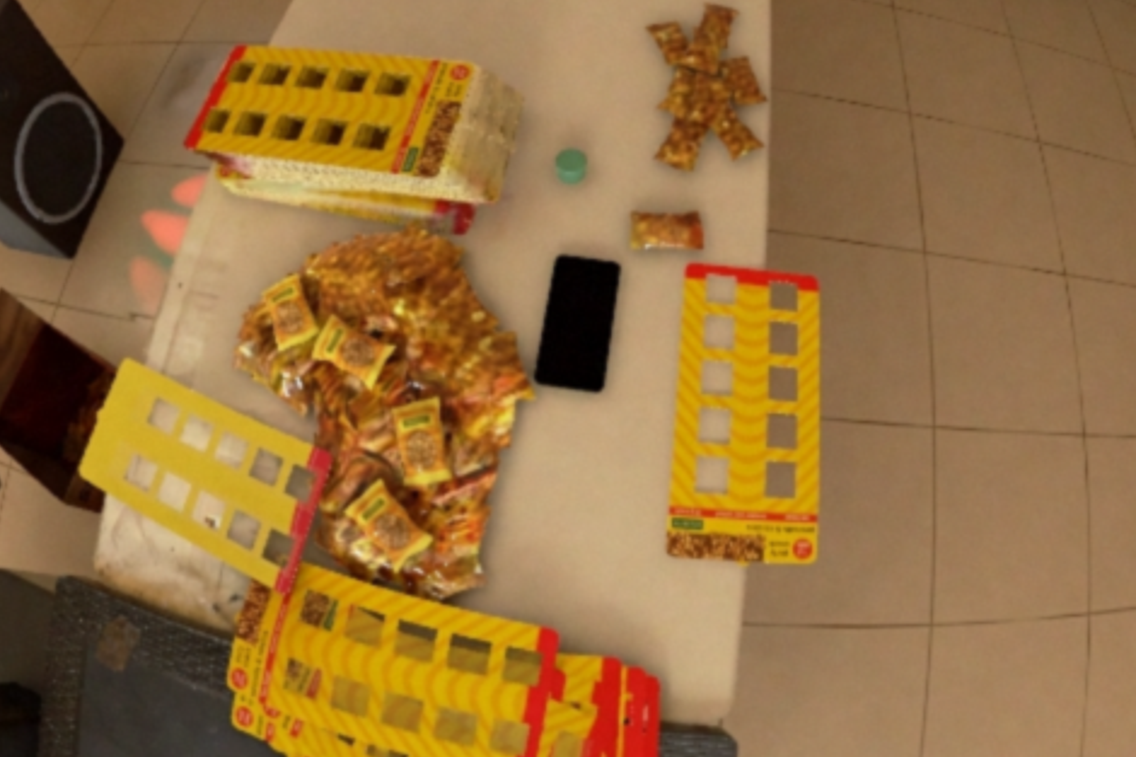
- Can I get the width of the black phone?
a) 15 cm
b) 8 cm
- b) 8 cm
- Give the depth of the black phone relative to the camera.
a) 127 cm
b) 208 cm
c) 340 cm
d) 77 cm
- d) 77 cm
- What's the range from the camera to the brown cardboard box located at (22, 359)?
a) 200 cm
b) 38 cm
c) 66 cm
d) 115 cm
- d) 115 cm
